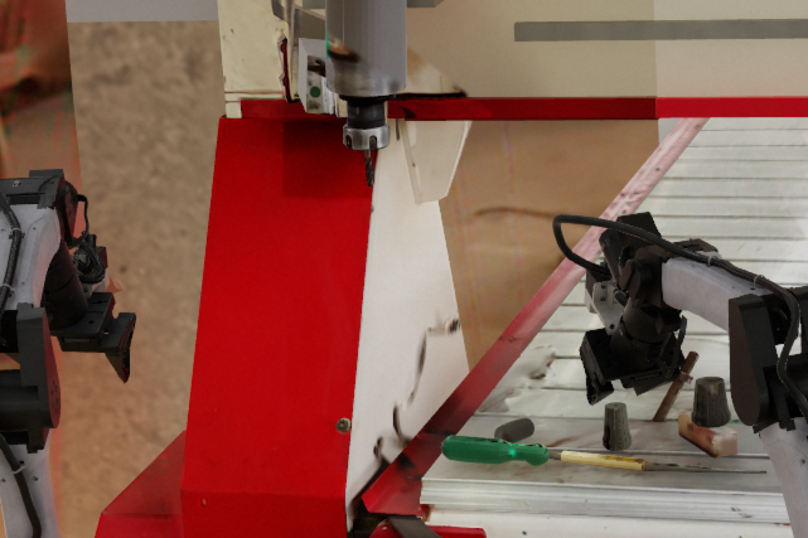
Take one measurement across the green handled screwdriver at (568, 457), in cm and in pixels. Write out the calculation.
Actual size ≈ 36.6 cm
Edge pixels: (441, 447), (766, 473)
Size in pixels = sqrt((766 - 441)^2 + (473 - 447)^2) = 326 px
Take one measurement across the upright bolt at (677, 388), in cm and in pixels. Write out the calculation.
Actual size ≈ 9.1 cm
Edge pixels: (659, 421), (697, 354)
Size in pixels = sqrt((697 - 659)^2 + (421 - 354)^2) = 77 px
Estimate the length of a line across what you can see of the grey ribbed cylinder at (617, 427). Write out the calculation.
Actual size ≈ 5.5 cm
Edge pixels: (617, 402), (617, 450)
Size in pixels = 450 - 402 = 48 px
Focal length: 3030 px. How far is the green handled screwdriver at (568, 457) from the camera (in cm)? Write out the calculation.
Distance from the camera = focal length * actual size / size in pixels = 3030 * 36.6 / 326 = 340.2 cm
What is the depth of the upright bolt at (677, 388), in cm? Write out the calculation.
Distance from the camera = focal length * actual size / size in pixels = 3030 * 9.1 / 77 = 358.1 cm
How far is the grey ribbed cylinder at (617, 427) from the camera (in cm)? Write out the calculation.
Distance from the camera = focal length * actual size / size in pixels = 3030 * 5.5 / 48 = 347.2 cm
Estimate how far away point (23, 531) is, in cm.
307.4
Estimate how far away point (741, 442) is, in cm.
345.2
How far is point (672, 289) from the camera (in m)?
3.13
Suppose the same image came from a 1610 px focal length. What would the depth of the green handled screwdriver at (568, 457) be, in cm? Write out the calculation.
Distance from the camera = focal length * actual size / size in pixels = 1610 * 36.6 / 326 = 180.8 cm
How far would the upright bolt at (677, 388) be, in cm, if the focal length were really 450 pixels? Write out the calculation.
Distance from the camera = focal length * actual size / size in pixels = 450 * 9.1 / 77 = 53.2 cm
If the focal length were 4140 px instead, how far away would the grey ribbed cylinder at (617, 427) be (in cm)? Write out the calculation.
Distance from the camera = focal length * actual size / size in pixels = 4140 * 5.5 / 48 = 474.4 cm
